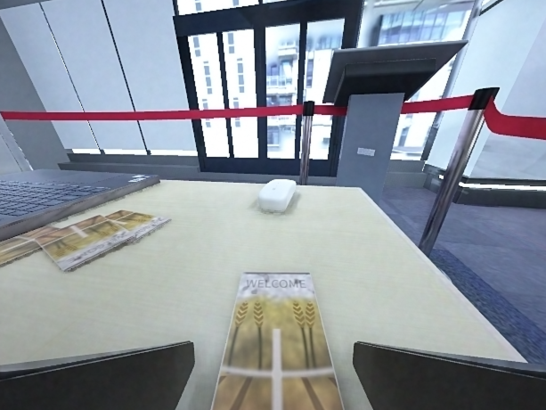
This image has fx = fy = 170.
> If I drew a straight line from the dark gray laptop near (74, 192) to the grey stand near (350, 85), how long would it be? (Unit: cm) No need to be exact. Just the number.
92
> What's the z-distance of the belt posts near (479, 107) from the camera? (Unit: cm) No need to be exact. Just the number.
72
> Work out how far the white mouse near (267, 198) is from the camera's viewpoint. (Unit: cm) No need to be exact. Just the number.
23
> Next, the distance between the card near (103, 233) and pixel (429, 370). (Unit: cm) No need to be exact. Just the number.
26
> What is the range offset of the card near (103, 233) behind pixel (432, 375)? (Unit: cm) No need to be exact. Just the number.
14
> the depth at pixel (57, 259)? (Unit: cm) No need to be exact. Just the number.
15
> Looking at this photo, what's the depth of the grey stand near (350, 85)? (Unit: cm) No need to be exact. Just the number.
74
